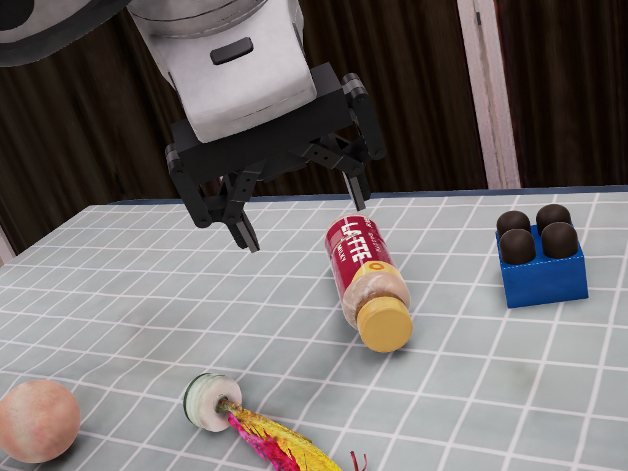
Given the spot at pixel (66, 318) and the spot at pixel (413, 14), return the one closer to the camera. spot at pixel (66, 318)
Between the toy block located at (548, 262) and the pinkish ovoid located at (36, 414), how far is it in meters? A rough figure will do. 0.40
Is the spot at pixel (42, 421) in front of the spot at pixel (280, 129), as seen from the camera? No.
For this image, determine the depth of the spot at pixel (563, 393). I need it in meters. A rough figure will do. 0.47
